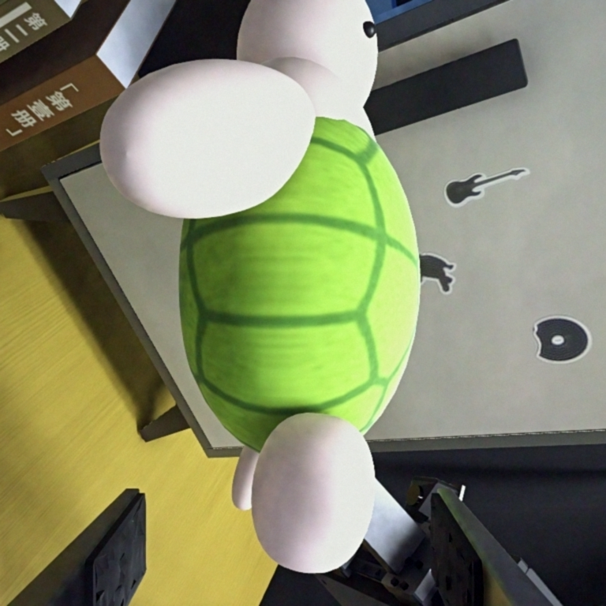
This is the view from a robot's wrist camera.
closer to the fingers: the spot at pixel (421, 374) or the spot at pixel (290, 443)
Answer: The spot at pixel (290, 443).
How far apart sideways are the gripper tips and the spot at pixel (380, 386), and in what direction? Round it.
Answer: Approximately 4 cm right.
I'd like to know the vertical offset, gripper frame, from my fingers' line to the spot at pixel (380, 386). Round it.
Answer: 3 cm up in the wrist view.
